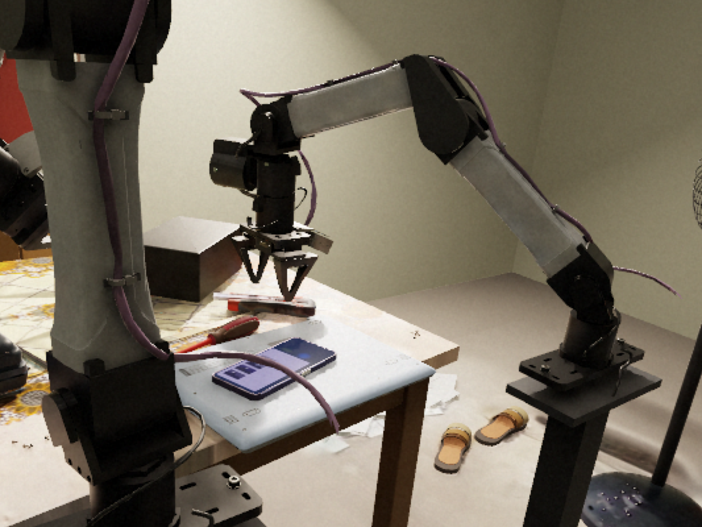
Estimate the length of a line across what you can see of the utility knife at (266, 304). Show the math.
Physical span ≈ 13.8 cm
Endpoints: (227, 302), (316, 307)
Span in the image = √((316 − 227)² + (307 − 302)²) = 89 px
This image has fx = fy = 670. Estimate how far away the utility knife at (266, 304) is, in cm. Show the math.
Distance = focal length × physical span ÷ span in the image = 670 × 13.8 ÷ 89 = 103.9 cm
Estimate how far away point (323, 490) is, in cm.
213.2
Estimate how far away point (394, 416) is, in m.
1.051
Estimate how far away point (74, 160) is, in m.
0.403
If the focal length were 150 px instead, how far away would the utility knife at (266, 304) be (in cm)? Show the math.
Distance = focal length × physical span ÷ span in the image = 150 × 13.8 ÷ 89 = 23.3 cm
